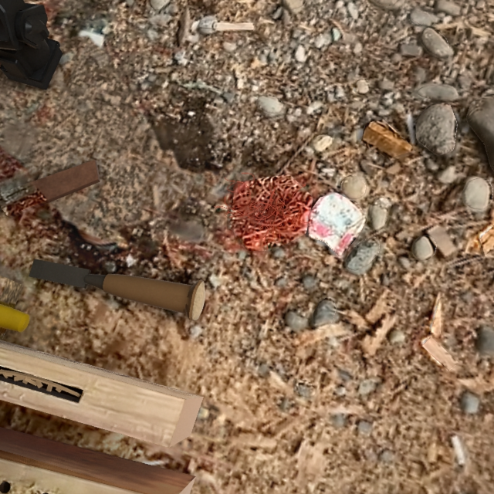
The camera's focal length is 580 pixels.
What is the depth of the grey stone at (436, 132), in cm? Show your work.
Real size: about 7.0 cm
Endpoints: (435, 103), (438, 155)
Size in pixels = sqrt((438 - 435)^2 + (155 - 103)^2) = 52 px
Distance = focal length * real size / size in pixels = 580 * 7.0 / 52 = 78.1 cm
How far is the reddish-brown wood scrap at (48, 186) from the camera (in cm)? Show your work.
Real size: about 3.5 cm
Endpoints: (45, 176), (54, 200)
Size in pixels = sqrt((54 - 45)^2 + (200 - 176)^2) = 26 px
Distance = focal length * real size / size in pixels = 580 * 3.5 / 26 = 78.1 cm
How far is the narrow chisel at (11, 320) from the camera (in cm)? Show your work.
Real size: about 2.4 cm
Endpoints: (9, 329), (15, 309)
Size in pixels = sqrt((15 - 9)^2 + (329 - 309)^2) = 21 px
Distance = focal length * real size / size in pixels = 580 * 2.4 / 21 = 66.3 cm
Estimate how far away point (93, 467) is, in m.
0.545
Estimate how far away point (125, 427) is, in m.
0.506
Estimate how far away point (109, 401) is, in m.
0.512
